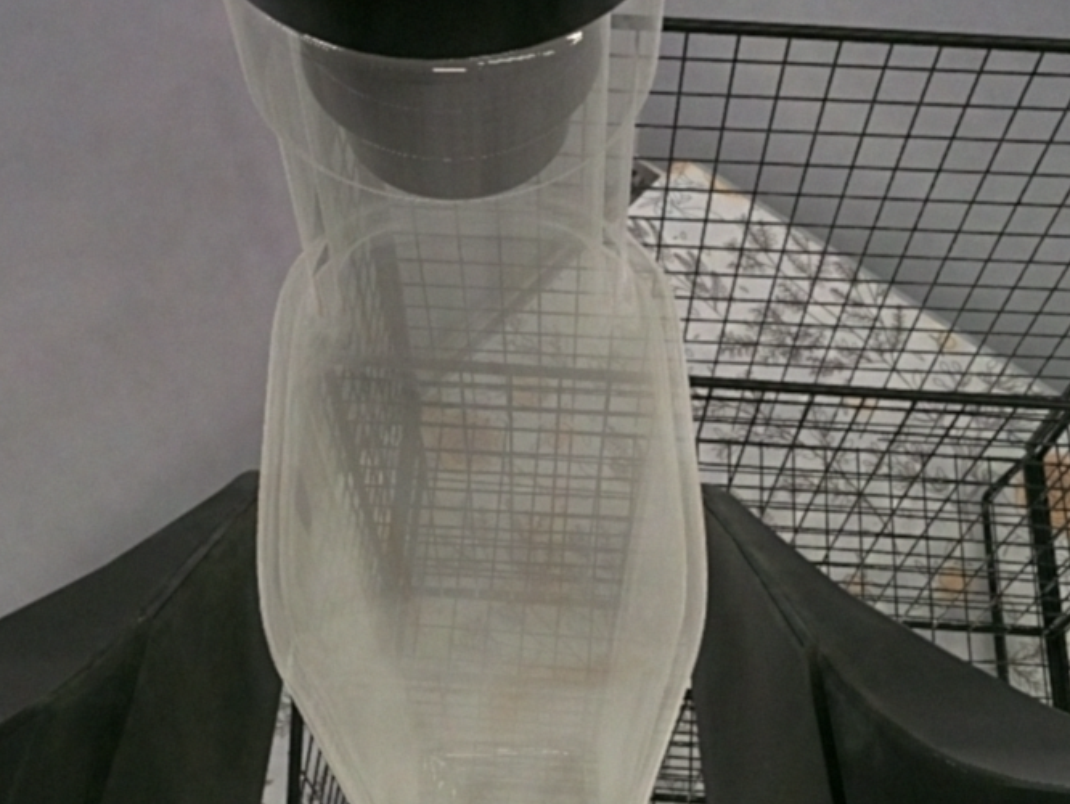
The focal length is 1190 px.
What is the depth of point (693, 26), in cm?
29.8
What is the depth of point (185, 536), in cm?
11.3
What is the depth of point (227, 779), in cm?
12.0
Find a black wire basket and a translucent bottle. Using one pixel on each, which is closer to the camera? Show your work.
Black wire basket: pixel (1054, 619), depth: about 44.1 cm
Translucent bottle: pixel (551, 420), depth: about 9.6 cm
Compare the depths: 9.6 < 44.1
Closer to the camera: translucent bottle
